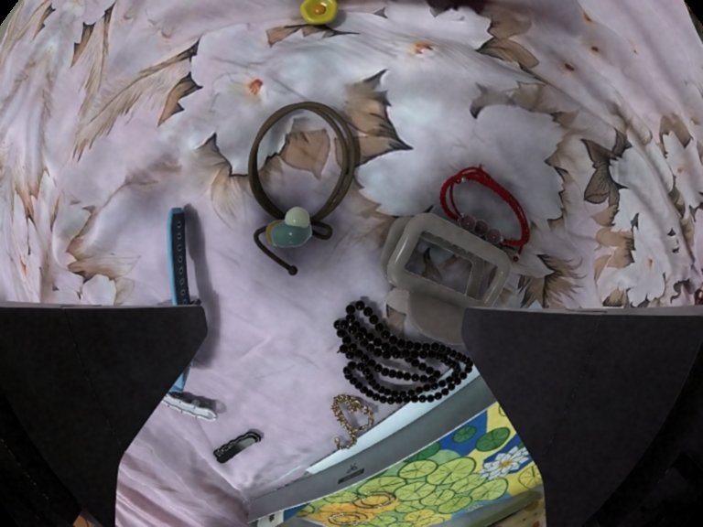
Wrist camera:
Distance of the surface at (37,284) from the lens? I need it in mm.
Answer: about 142 millimetres
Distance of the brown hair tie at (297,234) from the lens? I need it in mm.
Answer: about 128 millimetres
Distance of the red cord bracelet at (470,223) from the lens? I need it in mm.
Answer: about 147 millimetres
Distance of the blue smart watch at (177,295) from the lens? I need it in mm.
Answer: about 136 millimetres
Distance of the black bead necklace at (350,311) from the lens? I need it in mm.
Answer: about 163 millimetres
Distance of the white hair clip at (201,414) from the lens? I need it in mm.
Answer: about 191 millimetres
